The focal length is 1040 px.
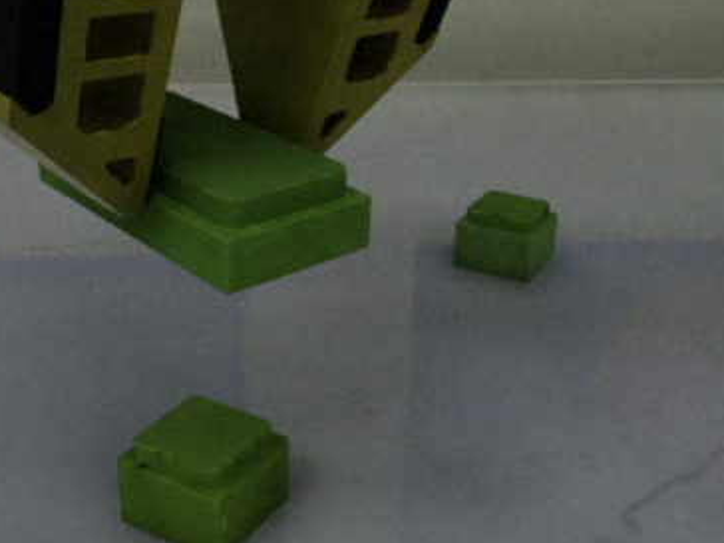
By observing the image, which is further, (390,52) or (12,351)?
(12,351)

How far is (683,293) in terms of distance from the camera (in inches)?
15.93

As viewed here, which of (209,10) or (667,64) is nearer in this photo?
(209,10)

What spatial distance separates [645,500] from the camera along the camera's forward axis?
0.937 feet

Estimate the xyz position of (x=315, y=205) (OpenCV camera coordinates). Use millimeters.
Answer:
(-8, -11, 175)

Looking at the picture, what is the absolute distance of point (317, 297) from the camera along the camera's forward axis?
0.389 metres

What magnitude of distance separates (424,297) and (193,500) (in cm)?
16.3

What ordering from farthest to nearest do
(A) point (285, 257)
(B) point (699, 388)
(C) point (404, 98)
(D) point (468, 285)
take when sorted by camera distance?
(C) point (404, 98)
(D) point (468, 285)
(B) point (699, 388)
(A) point (285, 257)

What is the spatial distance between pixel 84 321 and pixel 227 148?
20.0 centimetres

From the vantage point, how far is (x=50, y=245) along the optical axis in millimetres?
423

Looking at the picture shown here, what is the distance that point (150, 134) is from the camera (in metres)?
0.163

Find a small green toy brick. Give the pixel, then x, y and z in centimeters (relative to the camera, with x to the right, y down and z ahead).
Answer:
(514, 241), at (5.8, -1.2, 40.1)

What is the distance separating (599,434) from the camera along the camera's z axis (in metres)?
0.314

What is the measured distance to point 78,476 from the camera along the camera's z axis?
0.284 meters

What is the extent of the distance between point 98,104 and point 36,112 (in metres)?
0.021

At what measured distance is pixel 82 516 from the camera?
269 mm

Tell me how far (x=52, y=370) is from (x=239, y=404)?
6.4 cm

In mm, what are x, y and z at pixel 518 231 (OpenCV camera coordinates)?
(60, -15, 402)
